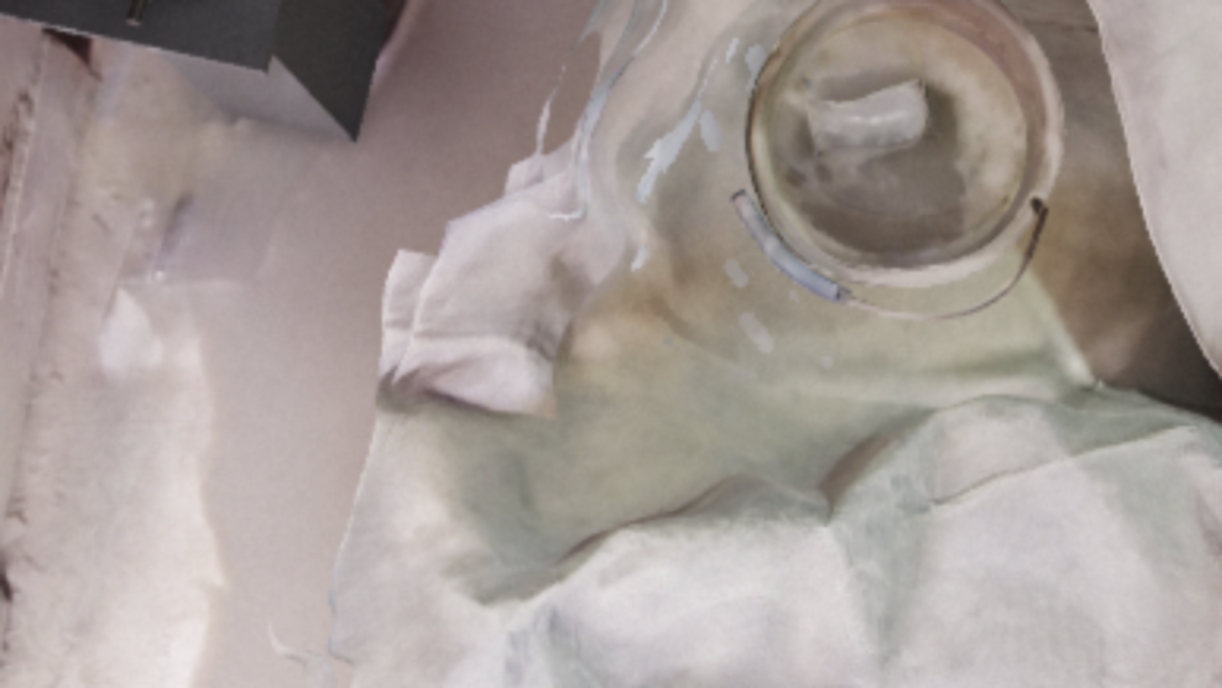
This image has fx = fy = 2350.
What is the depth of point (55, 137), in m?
2.29
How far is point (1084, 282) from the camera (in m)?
2.31
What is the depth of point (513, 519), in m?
2.08
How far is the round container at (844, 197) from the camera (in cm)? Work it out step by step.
Actual size ≈ 28.5 cm
Edges: (748, 105), (1053, 182)
Apparent size = √((1053 − 748)² + (182 − 105)²) = 315 px
Distance = focal length × actual size ÷ apparent size = 2350 × 28.5 ÷ 315 = 212.6 cm
